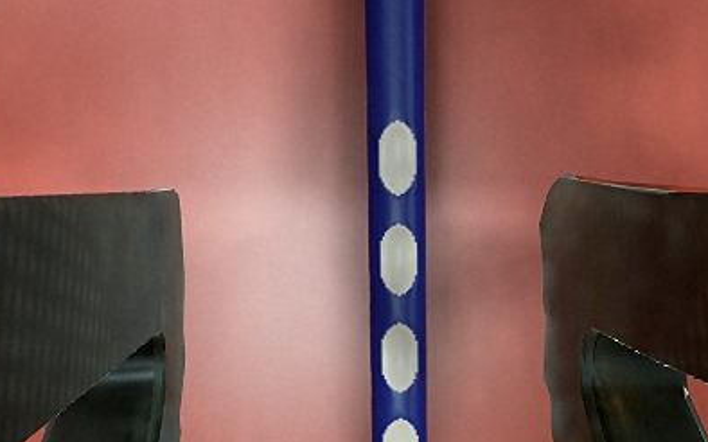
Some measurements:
Weighing the spot at pixel <557, 315> against the spot at pixel <667, 63> for camera distance, the nearer is the spot at pixel <557, 315>.
The spot at pixel <539, 27> lies at a distance from the spot at pixel <531, 101> of about 1.0 centimeters.
The 3D distance between the spot at pixel <667, 63> and the spot at pixel <383, 132> comes to 3.9 centimeters.
The camera is separated from the spot at pixel <99, 67> by 14.3 centimeters.
The camera sees the spot at pixel <383, 132> at a depth of 13.8 centimeters.
The spot at pixel <455, 374> and the spot at pixel <99, 67> sit about 6.5 centimeters from each other.
The spot at pixel <539, 27> lies at roughly 14.3 centimeters from the camera.
